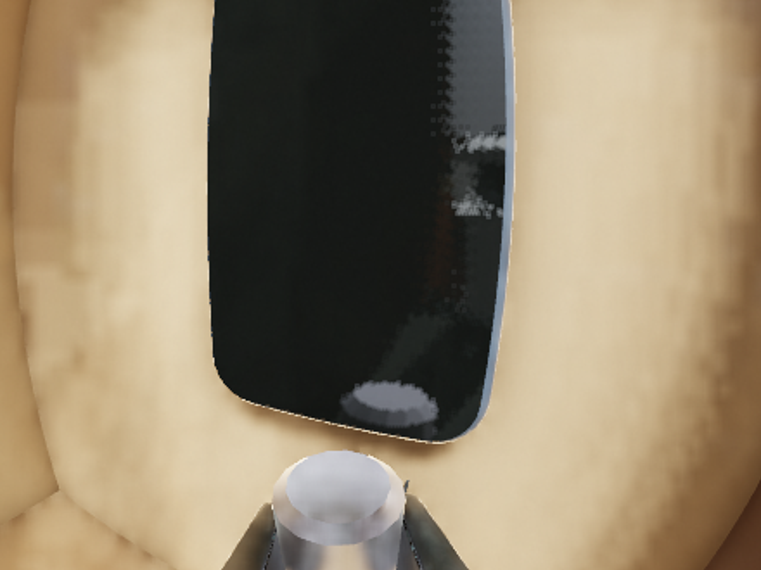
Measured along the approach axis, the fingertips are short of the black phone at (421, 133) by 1.9 centimetres.
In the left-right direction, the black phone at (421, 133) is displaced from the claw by 1.5 centimetres right.
